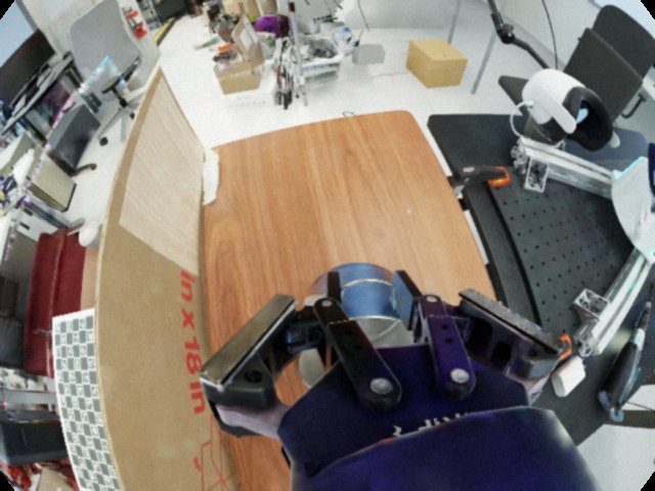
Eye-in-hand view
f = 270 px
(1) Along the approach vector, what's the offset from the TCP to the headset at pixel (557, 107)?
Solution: 14.4 centimeters
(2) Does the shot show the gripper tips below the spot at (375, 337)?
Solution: no
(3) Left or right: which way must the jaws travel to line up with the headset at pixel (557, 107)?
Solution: right
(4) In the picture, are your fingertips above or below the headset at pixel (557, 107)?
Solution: below
